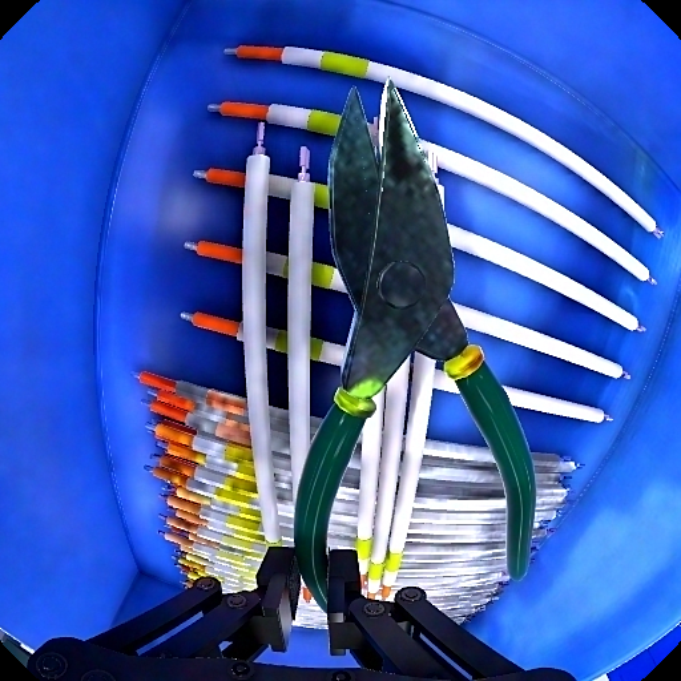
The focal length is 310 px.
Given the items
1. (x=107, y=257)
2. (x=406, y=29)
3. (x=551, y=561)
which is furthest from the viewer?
(x=551, y=561)

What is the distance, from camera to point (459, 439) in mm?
136

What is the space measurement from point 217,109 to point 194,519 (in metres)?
0.190

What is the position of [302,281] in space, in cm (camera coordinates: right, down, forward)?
(-1.2, -1.9, 9.6)

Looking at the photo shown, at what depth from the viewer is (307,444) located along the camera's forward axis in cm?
11.2

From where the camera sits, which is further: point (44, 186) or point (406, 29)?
point (406, 29)

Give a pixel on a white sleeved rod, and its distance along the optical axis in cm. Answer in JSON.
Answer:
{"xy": [218, 416], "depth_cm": 12.2}

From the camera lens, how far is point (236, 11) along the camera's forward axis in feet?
0.245

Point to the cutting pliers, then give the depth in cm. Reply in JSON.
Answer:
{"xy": [411, 277], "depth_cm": 5.0}

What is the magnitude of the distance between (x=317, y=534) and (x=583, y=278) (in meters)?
0.148

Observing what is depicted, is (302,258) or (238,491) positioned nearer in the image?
(302,258)

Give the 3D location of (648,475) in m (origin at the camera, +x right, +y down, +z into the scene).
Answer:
(0.183, 0.080, 0.108)

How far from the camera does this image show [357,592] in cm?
6.1

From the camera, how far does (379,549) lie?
12.7cm

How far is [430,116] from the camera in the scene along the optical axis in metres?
0.094

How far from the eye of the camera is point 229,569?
15.1 cm

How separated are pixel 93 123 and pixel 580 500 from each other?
0.335 m

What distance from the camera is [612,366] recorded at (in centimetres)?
11.9

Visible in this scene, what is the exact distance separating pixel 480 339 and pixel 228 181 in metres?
0.115
